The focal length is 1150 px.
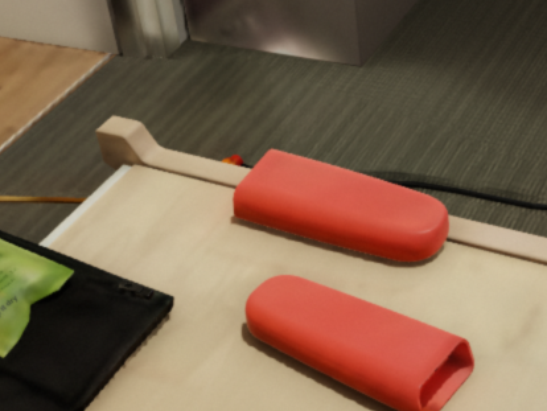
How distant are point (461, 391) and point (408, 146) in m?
1.407

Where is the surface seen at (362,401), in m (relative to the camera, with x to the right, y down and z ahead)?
(0.040, 0.087, 0.513)

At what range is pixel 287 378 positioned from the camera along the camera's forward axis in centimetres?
53.0

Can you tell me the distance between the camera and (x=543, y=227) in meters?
1.686

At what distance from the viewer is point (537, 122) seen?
1.908 meters

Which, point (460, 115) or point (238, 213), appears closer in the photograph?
point (238, 213)

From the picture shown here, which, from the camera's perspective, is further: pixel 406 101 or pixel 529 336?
pixel 406 101

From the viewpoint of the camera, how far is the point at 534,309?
54.5cm

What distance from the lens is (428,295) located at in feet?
1.847

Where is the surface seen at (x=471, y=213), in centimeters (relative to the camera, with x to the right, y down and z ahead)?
(29.8, 1.2, 173.4)

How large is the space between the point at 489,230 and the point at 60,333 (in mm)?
223

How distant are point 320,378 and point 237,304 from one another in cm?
6.9

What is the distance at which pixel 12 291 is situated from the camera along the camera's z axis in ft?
1.890

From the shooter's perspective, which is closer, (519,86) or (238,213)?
(238,213)

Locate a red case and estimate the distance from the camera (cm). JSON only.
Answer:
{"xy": [344, 348], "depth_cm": 51.5}

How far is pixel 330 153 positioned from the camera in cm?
190.7

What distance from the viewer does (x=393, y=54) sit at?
2.144m

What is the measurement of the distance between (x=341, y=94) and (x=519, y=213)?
465 mm
